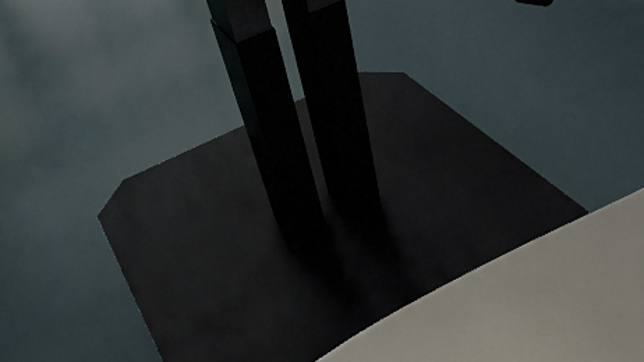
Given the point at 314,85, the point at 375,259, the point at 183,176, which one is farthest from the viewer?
the point at 183,176

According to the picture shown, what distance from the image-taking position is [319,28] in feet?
2.718

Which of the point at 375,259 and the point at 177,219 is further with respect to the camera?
the point at 177,219

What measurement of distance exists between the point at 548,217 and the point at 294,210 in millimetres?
364

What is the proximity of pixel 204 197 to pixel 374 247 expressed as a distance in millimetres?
314

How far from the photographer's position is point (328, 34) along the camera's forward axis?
0.838 meters

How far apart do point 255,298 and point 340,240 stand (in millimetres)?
149

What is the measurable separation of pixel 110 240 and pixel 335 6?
54.0cm

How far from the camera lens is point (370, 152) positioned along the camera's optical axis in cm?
98.0

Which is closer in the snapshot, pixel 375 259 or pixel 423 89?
pixel 375 259

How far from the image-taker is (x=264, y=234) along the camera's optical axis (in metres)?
1.056

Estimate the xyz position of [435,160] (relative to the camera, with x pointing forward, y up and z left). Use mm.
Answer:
(1108, 33, -184)

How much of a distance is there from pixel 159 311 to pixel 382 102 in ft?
1.761

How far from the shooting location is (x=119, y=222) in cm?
113.8

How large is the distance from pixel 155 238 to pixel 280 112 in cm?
35.2

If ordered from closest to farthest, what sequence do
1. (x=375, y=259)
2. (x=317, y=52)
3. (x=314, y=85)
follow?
(x=317, y=52), (x=314, y=85), (x=375, y=259)

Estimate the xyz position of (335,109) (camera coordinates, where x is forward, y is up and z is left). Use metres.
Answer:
(0.907, 0.094, -0.018)

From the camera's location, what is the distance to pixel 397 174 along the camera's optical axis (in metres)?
1.100

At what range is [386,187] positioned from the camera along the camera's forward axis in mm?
1083

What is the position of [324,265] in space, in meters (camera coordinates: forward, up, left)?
(0.988, -0.120, -0.003)

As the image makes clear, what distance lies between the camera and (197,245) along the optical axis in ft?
3.495

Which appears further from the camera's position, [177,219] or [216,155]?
[216,155]

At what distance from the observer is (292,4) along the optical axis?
847 mm
